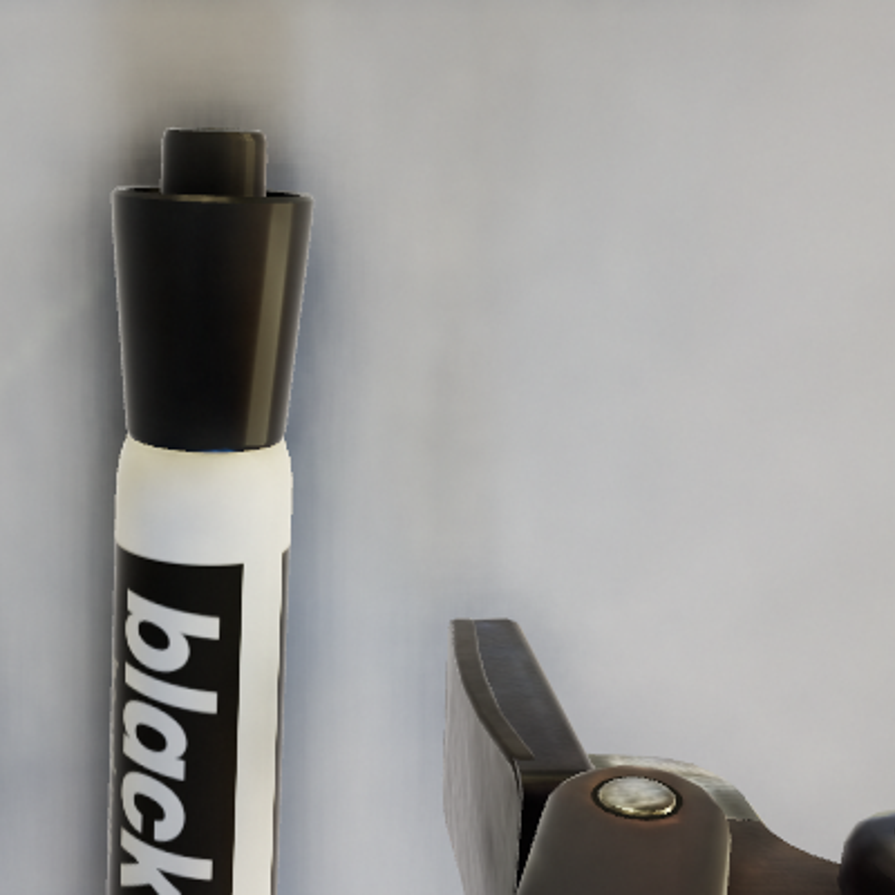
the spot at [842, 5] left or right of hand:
right
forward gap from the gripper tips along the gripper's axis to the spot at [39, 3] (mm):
8
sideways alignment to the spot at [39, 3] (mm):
16 left
